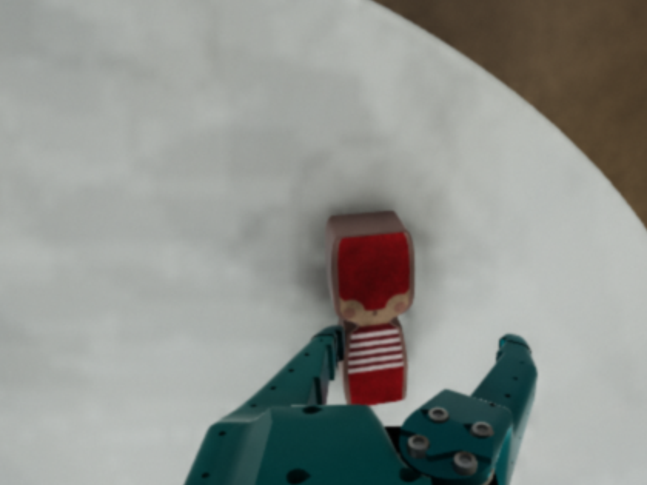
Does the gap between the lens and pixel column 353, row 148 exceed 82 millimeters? yes
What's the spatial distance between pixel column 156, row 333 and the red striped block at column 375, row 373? 82 millimeters
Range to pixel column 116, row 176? 177 millimeters
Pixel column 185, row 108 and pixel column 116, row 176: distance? 31 millimeters
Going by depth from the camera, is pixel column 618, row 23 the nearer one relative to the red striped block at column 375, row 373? no
